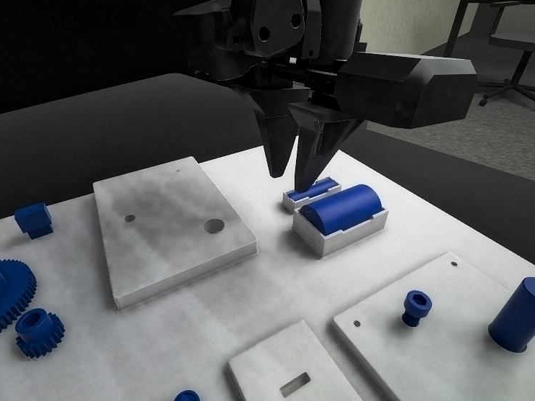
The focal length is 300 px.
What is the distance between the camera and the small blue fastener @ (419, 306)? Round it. 17 cm
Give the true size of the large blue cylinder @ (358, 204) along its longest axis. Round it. 6 cm
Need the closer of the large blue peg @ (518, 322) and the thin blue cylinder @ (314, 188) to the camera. the large blue peg
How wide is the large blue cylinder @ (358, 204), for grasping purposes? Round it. 3 cm
